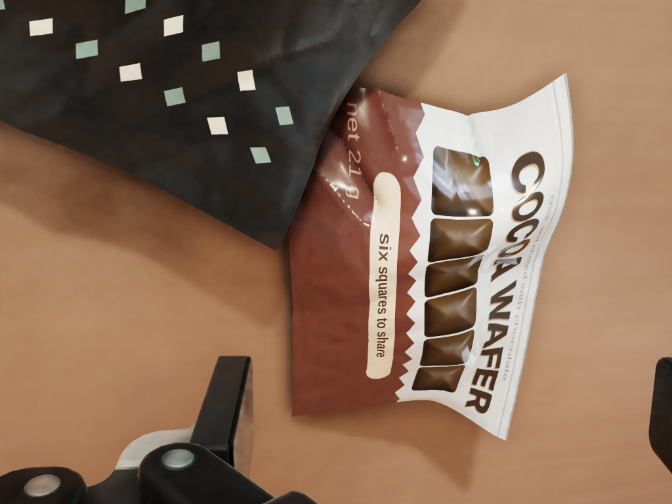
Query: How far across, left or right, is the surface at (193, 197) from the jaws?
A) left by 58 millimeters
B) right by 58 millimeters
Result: A
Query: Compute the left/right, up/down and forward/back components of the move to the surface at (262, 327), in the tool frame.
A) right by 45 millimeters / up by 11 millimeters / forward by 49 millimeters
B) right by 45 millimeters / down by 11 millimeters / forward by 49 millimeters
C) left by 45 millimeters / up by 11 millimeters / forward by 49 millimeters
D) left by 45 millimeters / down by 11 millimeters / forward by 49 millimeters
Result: D
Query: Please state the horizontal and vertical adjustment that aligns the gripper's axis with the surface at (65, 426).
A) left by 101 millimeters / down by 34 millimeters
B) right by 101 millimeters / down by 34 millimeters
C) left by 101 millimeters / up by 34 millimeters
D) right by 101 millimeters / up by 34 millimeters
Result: A
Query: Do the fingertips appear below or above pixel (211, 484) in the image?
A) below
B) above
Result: B
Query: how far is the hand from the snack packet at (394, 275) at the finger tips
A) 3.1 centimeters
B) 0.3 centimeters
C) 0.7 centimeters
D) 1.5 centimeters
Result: A
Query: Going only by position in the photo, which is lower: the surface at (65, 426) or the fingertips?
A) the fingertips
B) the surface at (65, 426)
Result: B
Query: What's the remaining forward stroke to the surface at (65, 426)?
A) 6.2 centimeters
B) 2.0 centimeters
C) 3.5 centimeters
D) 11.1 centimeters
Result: C
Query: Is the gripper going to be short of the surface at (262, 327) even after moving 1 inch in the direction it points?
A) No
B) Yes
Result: B
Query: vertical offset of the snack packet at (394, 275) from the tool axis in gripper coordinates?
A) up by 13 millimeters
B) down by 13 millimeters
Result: A
